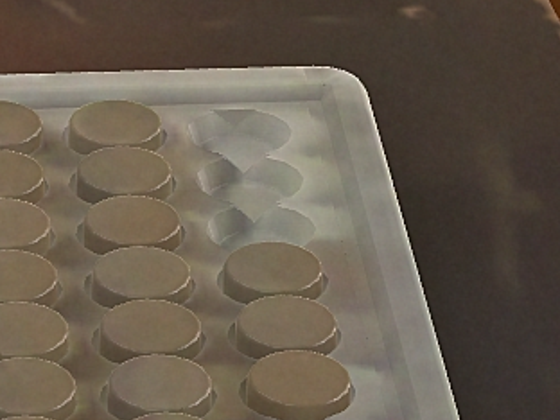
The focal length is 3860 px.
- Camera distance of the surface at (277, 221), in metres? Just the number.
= 0.455
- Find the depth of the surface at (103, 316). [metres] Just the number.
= 0.432
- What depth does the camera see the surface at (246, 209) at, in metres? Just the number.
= 0.460
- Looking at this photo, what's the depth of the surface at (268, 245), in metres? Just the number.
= 0.442
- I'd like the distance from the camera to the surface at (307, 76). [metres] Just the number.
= 0.477
